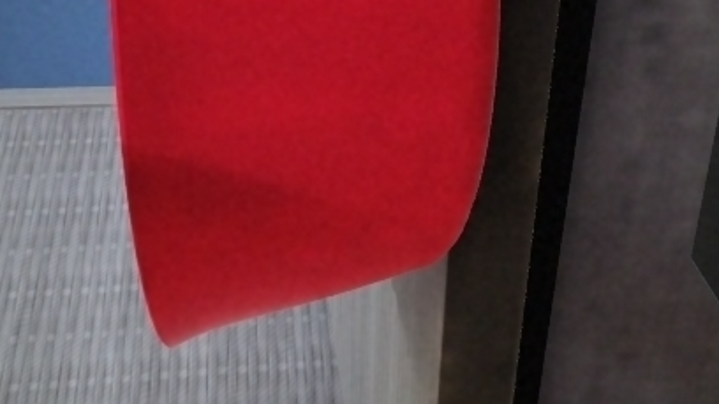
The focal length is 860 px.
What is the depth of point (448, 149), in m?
0.112
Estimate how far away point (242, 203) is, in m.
0.105
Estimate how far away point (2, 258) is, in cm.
49.0
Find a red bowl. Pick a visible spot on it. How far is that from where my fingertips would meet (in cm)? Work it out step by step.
Where the fingertips would meet: at (307, 178), depth: about 8.4 cm
Red bowl: at (342, 96), depth: about 10.2 cm
Forward = object depth - fingertip depth = 10.2 - 8.4 = 1.8 cm
Right of the fingertips: about 0.3 cm
Down from the fingertips: about -0.9 cm
Distance = sqrt(forward^2 + right^2 + down^2) = sqrt(1.8^2 + 0.3^2 + (-0.9)^2) = 2.0 cm
